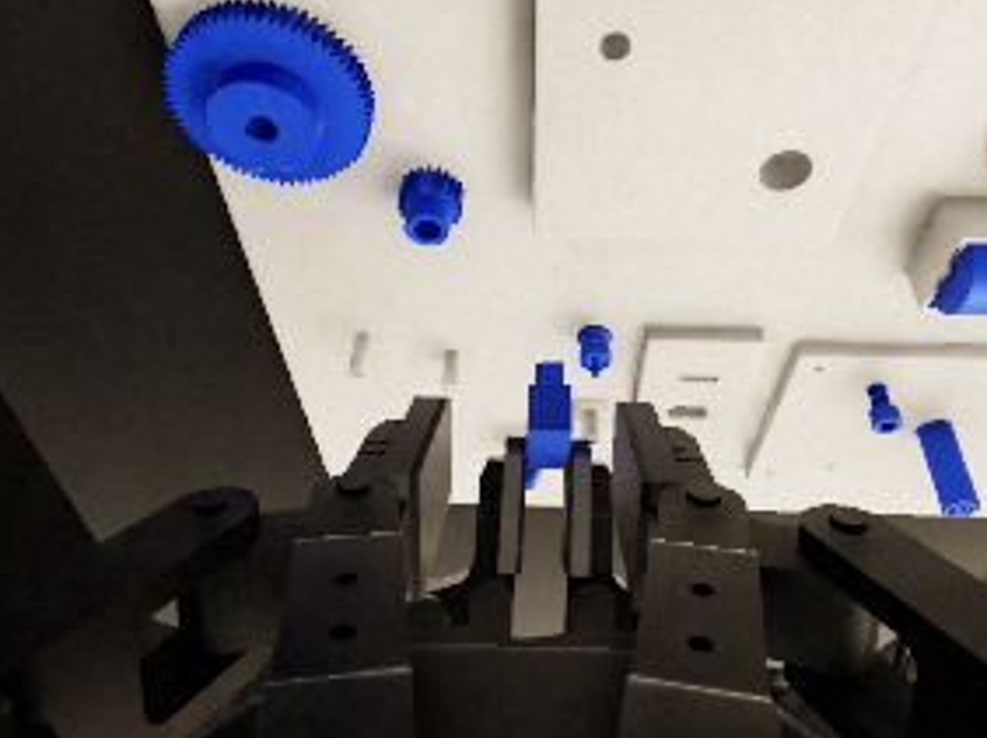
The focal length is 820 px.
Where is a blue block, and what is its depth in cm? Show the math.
Location: (554, 403)
Edge pixels: (549, 361), (549, 467)
Span in the image = 467 - 361 = 106 px
True span: about 3.1 cm
Depth = focal length * true span / span in the image = 820 * 3.1 / 106 = 24.0 cm
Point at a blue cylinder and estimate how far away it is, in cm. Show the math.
Location: (932, 445)
Edge pixels: (931, 419), (964, 517)
Span in the image = sqrt((964 - 931)^2 + (517 - 419)^2) = 103 px
True span: about 4.5 cm
Depth = focal length * true span / span in the image = 820 * 4.5 / 103 = 35.8 cm
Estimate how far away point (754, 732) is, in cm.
6.3
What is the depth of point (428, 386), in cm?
38.4
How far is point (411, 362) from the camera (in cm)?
37.0
